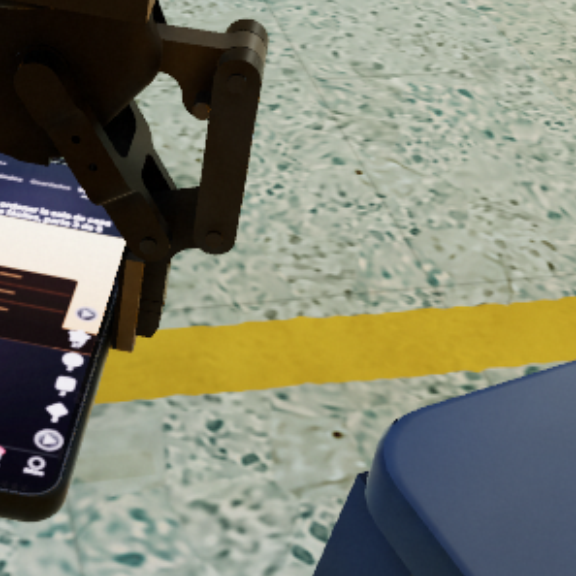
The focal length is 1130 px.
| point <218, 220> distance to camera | 31.3 centimeters |
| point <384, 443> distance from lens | 42.1 centimeters |
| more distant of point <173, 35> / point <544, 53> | point <544, 53> |
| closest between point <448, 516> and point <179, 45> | point <179, 45> |
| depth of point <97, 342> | 33.4 centimeters |
